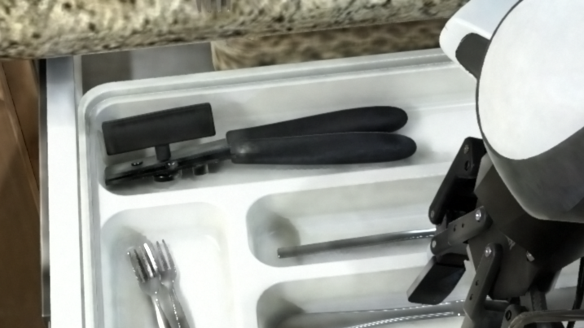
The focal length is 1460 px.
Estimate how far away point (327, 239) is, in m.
0.941
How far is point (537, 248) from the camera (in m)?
0.731
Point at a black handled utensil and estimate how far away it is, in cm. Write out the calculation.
Pixel: (312, 142)
Edges: (105, 149), (407, 122)
Apparent size = sqrt((407 - 105)^2 + (149 - 122)^2) = 303 px
Physical size ≈ 20.1 cm
Depth = focal length * physical size / apparent size = 1460 * 20.1 / 303 = 96.9 cm
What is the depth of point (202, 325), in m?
0.908
